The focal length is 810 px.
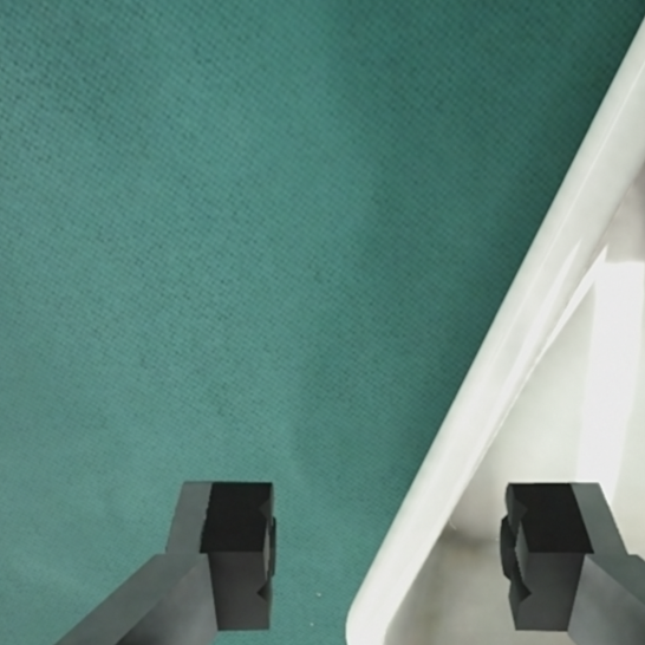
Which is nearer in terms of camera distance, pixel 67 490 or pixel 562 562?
pixel 562 562

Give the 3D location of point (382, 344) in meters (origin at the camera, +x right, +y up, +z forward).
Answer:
(0.015, -0.005, 0.201)

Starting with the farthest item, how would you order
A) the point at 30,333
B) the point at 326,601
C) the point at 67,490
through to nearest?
the point at 326,601 > the point at 67,490 > the point at 30,333

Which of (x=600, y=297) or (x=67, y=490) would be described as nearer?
(x=600, y=297)

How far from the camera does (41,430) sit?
22.0 cm

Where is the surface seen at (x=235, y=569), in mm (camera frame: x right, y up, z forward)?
(-13, -36, 120)

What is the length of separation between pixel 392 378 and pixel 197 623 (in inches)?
3.87

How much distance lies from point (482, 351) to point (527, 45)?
0.062 meters

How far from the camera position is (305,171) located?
17.8cm

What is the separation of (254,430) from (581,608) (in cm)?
11.4

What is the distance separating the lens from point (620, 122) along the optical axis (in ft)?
0.411

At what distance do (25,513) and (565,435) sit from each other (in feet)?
0.504

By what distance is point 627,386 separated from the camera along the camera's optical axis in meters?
0.202

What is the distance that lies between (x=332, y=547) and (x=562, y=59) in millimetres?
149

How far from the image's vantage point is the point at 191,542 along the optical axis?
4.70 inches

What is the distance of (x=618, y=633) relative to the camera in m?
0.114

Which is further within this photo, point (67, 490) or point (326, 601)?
point (326, 601)

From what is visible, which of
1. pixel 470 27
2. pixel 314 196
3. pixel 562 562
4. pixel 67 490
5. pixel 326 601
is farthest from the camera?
pixel 326 601

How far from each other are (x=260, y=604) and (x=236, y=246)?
89 millimetres

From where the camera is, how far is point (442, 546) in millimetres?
228

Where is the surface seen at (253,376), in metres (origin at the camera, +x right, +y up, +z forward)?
(-0.018, -0.014, 0.208)

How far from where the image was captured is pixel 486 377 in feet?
0.499

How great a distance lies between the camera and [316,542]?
23.9 cm
